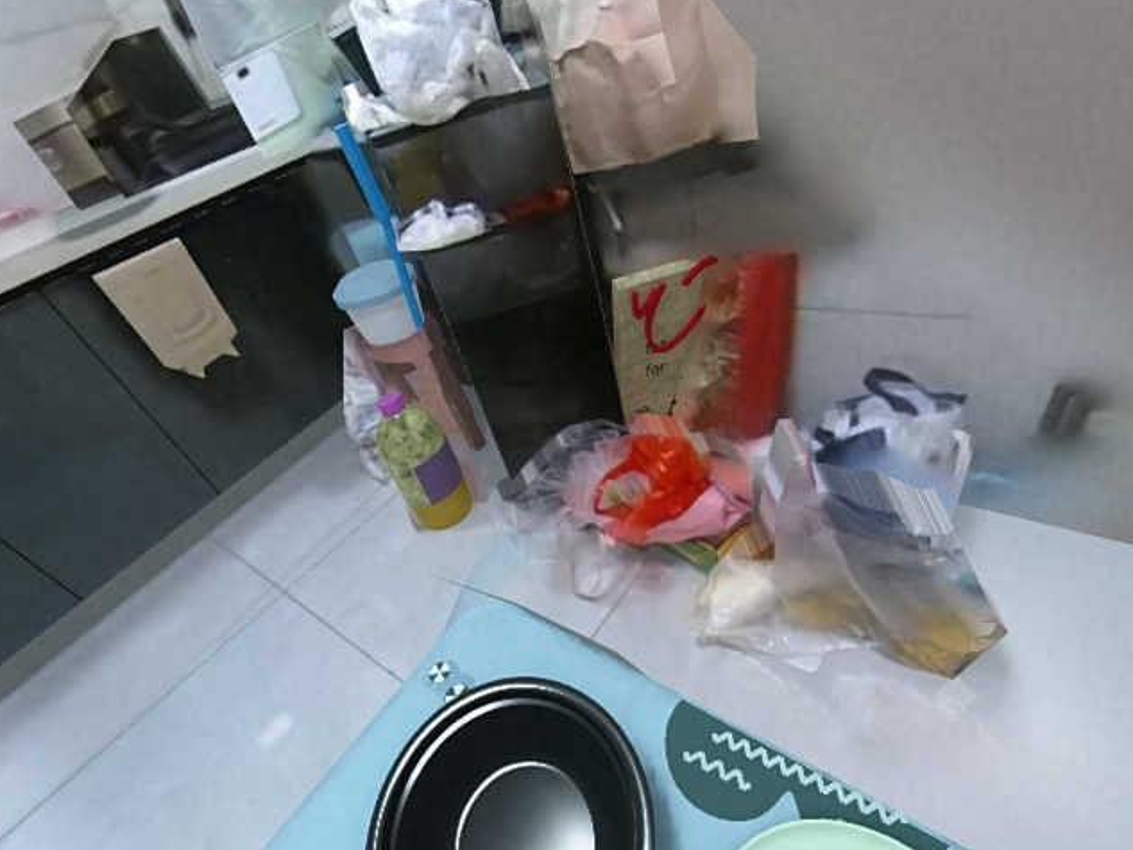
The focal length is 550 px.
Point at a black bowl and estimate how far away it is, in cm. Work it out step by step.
Pixel: (528, 795)
Edge pixels: (370, 821), (652, 821)
Apparent size = 652 - 370 = 282 px
Actual size ≈ 15.9 cm
Depth = focal length · actual size / apparent size = 550 · 15.9 / 282 = 31.0 cm
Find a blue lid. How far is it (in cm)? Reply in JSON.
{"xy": [383, 289], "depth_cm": 110.5}
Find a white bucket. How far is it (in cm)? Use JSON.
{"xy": [374, 330], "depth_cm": 116.3}
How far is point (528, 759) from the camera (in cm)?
35.9
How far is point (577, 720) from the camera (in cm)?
33.6
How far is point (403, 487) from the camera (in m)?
1.15
